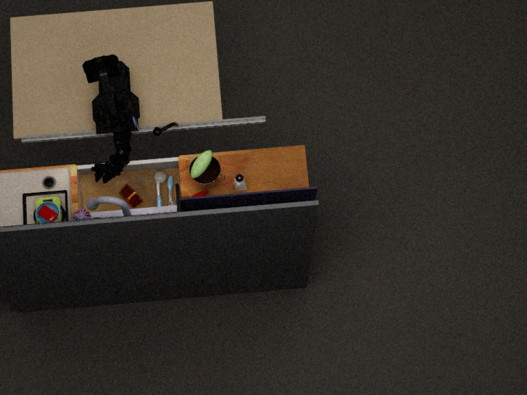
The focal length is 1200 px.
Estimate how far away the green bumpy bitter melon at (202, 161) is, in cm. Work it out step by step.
True size ≈ 10.6 cm
Opposite edges: (192, 177), (210, 150)
Size in the image = sqrt((210 - 192)^2 + (177 - 150)^2) = 32 px
Depth = focal length * true size / size in the image = 1200 * 10.6 / 32 = 397.5 cm
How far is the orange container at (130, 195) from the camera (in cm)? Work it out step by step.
True size ≈ 7.6 cm
Opposite edges: (122, 188), (138, 204)
Size in the image = sqrt((138 - 122)^2 + (204 - 188)^2) = 23 px
Depth = focal length * true size / size in the image = 1200 * 7.6 / 23 = 396.5 cm
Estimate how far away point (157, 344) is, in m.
4.48
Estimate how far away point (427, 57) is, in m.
4.82
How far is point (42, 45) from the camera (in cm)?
404.3
